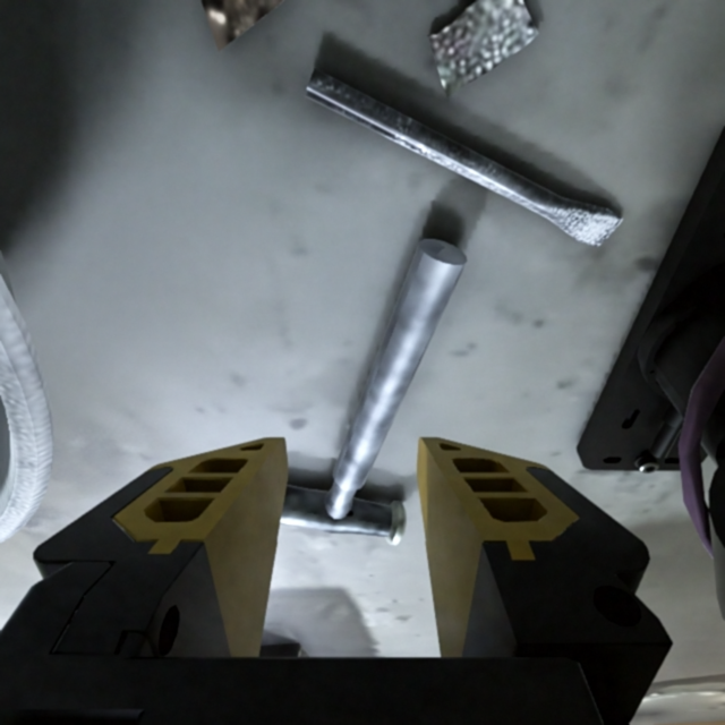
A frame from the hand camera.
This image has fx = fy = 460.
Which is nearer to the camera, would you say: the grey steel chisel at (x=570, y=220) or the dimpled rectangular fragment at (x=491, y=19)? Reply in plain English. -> The dimpled rectangular fragment, I think.
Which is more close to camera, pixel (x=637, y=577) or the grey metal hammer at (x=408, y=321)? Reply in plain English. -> pixel (x=637, y=577)
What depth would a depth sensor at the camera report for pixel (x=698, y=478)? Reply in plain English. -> Roughly 17.0 cm.
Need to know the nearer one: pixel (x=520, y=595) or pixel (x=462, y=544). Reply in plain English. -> Pixel (x=520, y=595), it seems.
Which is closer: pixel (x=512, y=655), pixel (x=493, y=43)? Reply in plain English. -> The nearer one is pixel (x=512, y=655).
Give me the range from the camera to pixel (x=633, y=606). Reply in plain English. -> Depth: 6.4 cm.
